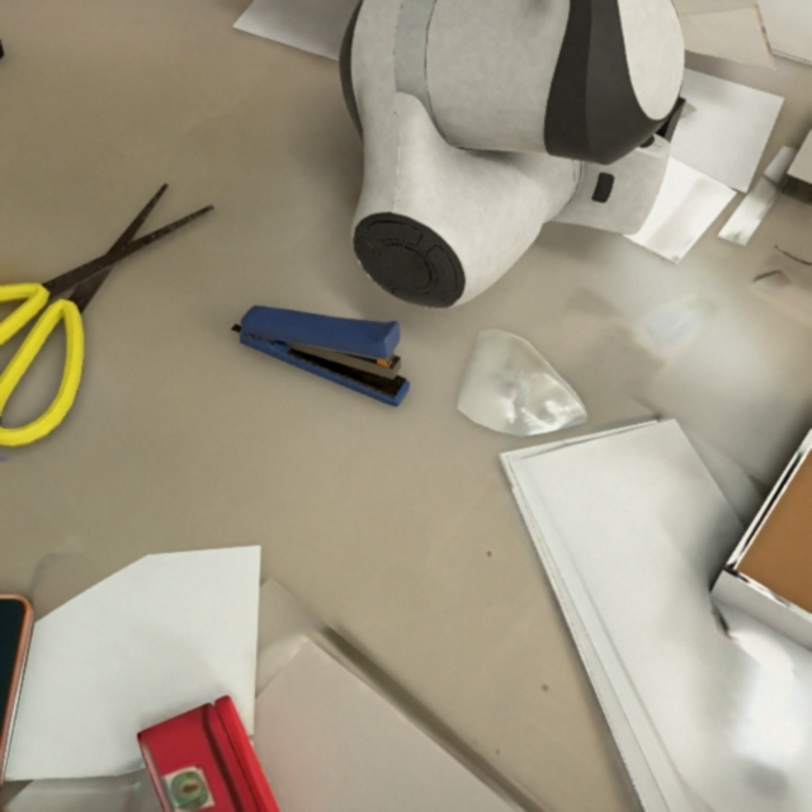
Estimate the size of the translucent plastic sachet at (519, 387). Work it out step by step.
Actual span ≈ 8.6 cm
Endpoints: (465, 366), (587, 415)
Span in the image = √((587 - 465)² + (415 - 366)²) = 131 px
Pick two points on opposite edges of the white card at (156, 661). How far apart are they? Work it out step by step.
Actual span ≈ 12.5 cm
Endpoints: (26, 668), (256, 657)
Span in the image = √((256 - 26)² + (668 - 657)²) = 230 px
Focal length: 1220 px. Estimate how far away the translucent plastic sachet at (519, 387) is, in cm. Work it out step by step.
Distance from the camera = focal length × actual span / span in the image = 1220 × 8.6 / 131 = 80.1 cm
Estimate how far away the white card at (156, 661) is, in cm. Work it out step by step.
Distance from the camera = focal length × actual span / span in the image = 1220 × 12.5 / 230 = 66.3 cm
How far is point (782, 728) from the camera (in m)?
0.660
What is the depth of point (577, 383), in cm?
80.5
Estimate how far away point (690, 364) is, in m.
0.820
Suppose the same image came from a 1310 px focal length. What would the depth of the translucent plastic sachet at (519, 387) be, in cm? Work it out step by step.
Distance from the camera = focal length × actual span / span in the image = 1310 × 8.6 / 131 = 86.0 cm
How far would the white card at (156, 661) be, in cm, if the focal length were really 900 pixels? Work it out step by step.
Distance from the camera = focal length × actual span / span in the image = 900 × 12.5 / 230 = 48.9 cm
